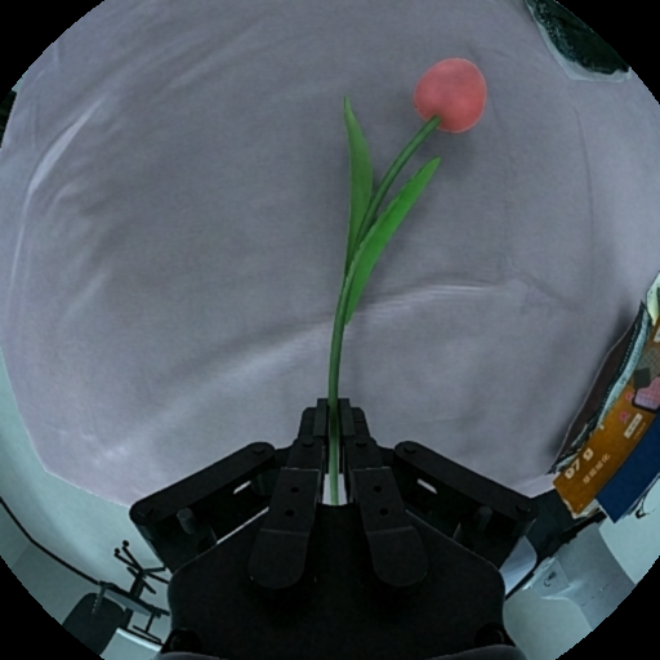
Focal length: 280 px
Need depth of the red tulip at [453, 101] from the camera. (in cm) 8.4 cm
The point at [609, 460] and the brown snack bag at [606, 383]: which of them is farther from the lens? The brown snack bag at [606, 383]
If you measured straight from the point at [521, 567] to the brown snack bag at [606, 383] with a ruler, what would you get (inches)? 14.6 in
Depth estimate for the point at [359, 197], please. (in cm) 11.9 cm
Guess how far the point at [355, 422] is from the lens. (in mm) 124 mm
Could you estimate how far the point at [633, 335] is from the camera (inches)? 5.7 in
